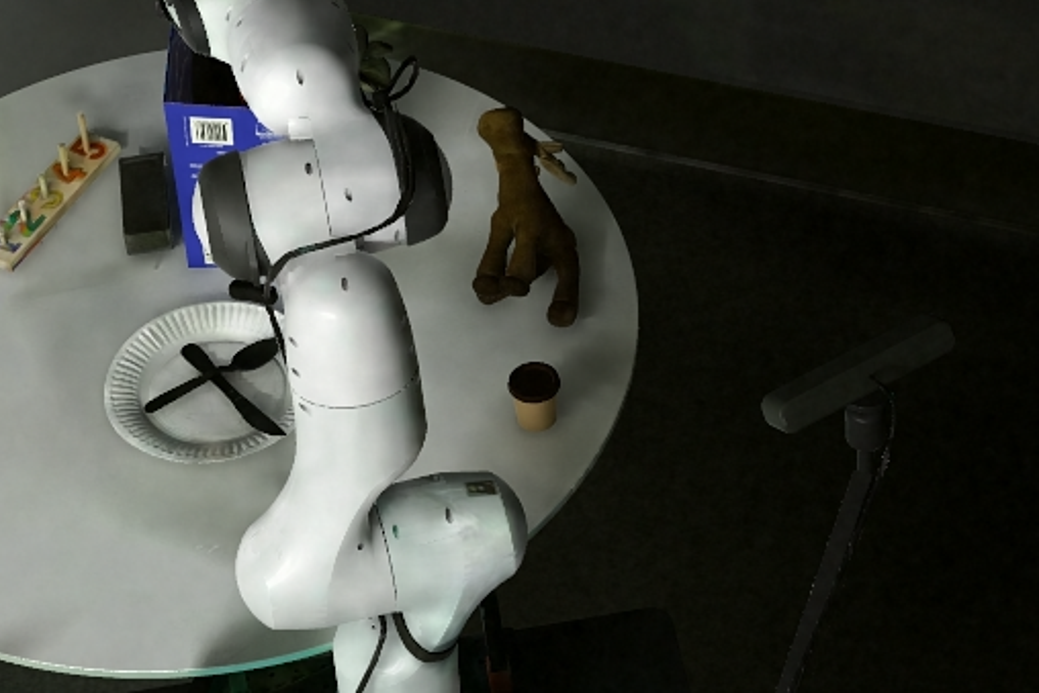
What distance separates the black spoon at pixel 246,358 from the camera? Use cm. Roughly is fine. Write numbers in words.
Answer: three hundred sixty-five centimetres
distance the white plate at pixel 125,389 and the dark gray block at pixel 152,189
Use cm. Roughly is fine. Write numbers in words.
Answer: twenty-eight centimetres
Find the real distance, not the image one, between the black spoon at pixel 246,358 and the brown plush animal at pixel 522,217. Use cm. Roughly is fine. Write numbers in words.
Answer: thirty-two centimetres
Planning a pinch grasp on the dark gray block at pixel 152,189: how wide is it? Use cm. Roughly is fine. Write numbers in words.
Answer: five centimetres
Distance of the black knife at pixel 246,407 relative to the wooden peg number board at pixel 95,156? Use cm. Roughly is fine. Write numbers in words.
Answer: forty-four centimetres
